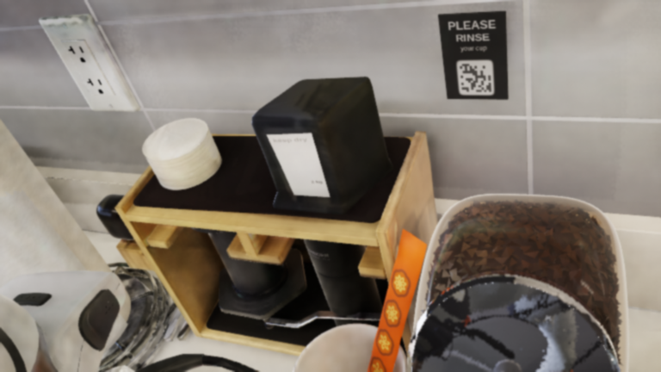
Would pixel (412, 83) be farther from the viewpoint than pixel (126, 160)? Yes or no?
no

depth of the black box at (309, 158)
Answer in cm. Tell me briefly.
42.0 cm or so.

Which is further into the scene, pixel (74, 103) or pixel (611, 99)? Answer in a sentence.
I think pixel (74, 103).

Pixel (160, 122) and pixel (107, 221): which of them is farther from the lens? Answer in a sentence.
Pixel (160, 122) lies farther out.

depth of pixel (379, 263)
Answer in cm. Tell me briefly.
44.4 cm or so.

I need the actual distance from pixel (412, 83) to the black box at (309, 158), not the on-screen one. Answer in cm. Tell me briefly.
Roughly 12.0 cm in a straight line.

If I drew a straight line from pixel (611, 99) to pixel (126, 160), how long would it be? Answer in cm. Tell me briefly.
Around 53.7 cm.

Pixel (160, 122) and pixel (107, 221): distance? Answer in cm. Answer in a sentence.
It's about 13.7 cm.

